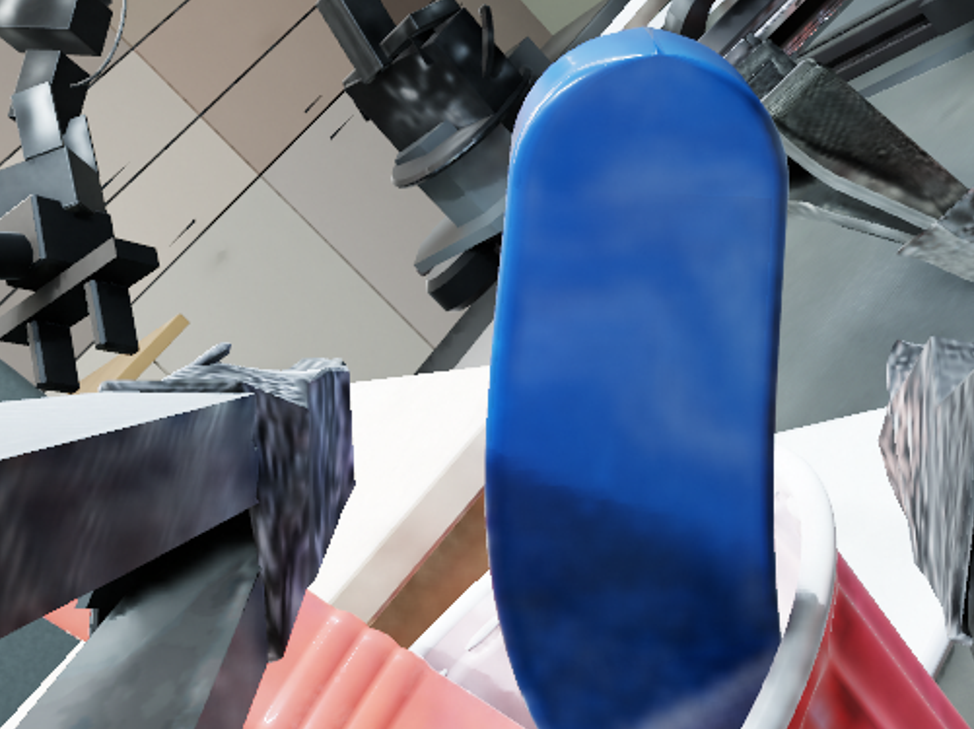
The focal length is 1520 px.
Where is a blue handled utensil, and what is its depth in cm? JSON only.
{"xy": [683, 317], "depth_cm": 13.4}
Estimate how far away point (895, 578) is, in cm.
35.2
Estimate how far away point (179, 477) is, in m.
0.105
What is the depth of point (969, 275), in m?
0.376
